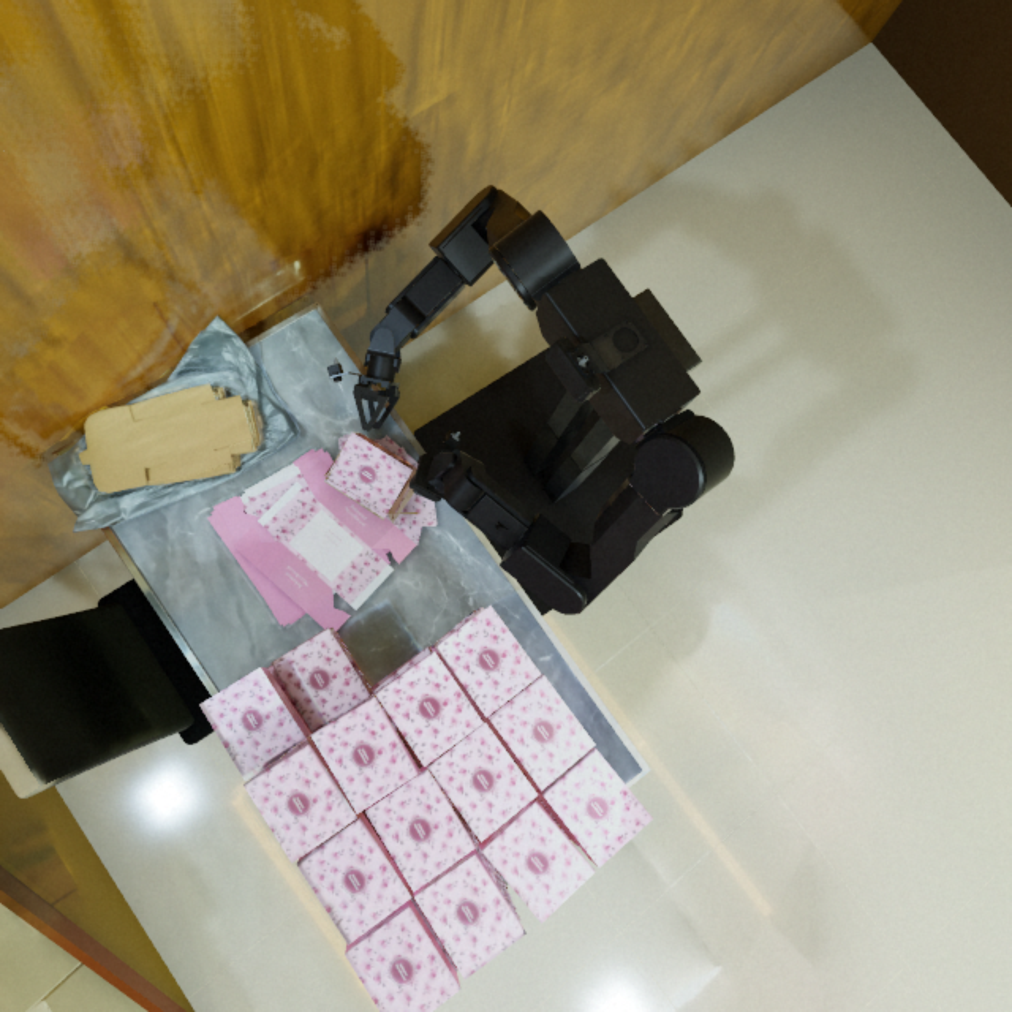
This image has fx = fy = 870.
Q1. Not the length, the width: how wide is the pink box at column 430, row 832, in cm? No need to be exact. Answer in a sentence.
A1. I'd say 12 cm.

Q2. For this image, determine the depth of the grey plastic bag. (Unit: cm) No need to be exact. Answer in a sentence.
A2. The camera is 179 cm from the grey plastic bag.

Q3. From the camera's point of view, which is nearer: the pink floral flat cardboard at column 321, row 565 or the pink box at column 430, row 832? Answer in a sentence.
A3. The pink box is closer to the camera.

